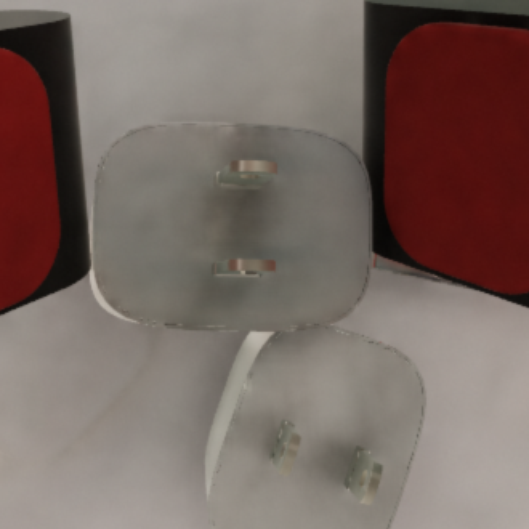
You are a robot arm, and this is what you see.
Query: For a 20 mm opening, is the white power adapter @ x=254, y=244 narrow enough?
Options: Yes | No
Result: No
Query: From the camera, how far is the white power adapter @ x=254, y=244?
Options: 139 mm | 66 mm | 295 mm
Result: 139 mm
